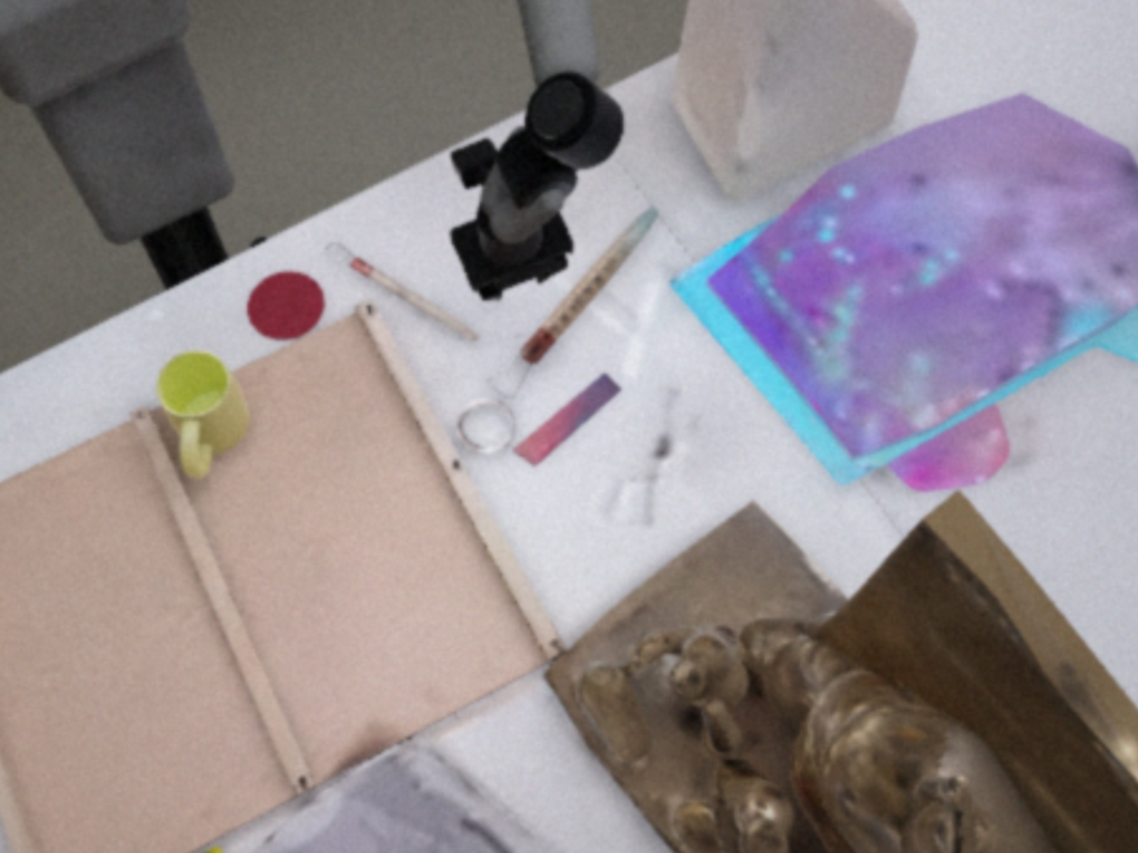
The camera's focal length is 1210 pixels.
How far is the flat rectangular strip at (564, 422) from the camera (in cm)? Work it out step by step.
Real size ≈ 13.1 cm
Edge pixels: (523, 458), (613, 381)
Size in pixels = √((613 − 523)² + (458 − 381)²) = 118 px
Depth = focal length × real size ÷ size in pixels = 1210 × 13.1 ÷ 118 = 134.3 cm
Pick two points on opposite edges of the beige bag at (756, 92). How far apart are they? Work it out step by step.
Real size ≈ 24.9 cm
Edge pixels: (671, 92), (902, 92)
Size in pixels = 902 − 671 = 231 px
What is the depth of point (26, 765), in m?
1.197
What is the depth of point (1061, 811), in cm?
86.6
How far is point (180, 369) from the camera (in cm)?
127.1
